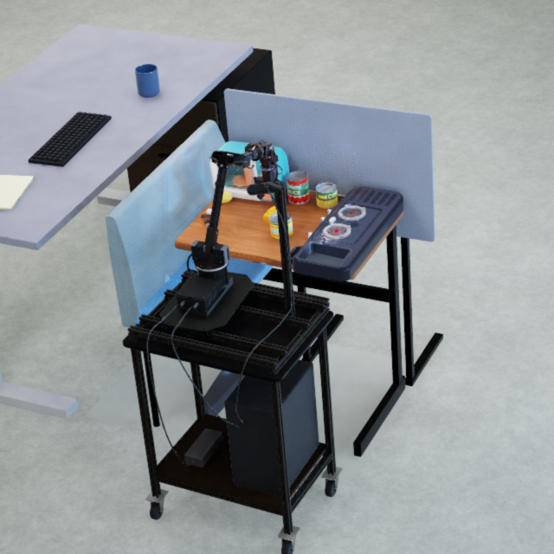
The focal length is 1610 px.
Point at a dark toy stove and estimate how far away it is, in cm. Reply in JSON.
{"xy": [325, 258], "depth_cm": 466.7}
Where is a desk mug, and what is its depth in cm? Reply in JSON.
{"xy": [145, 80], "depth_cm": 559.9}
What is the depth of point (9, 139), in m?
5.440
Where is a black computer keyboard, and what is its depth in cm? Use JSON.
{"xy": [60, 142], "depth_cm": 535.0}
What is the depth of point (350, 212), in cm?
481.4
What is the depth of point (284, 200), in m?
4.300
